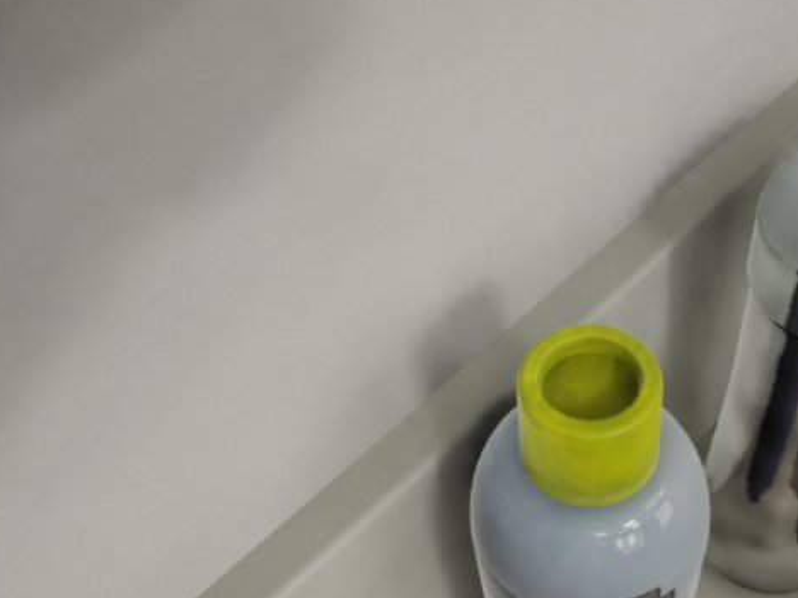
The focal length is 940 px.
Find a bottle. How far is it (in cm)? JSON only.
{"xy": [621, 585], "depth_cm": 22.1}
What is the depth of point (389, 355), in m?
0.235
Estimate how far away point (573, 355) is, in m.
0.213
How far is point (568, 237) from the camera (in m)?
0.270
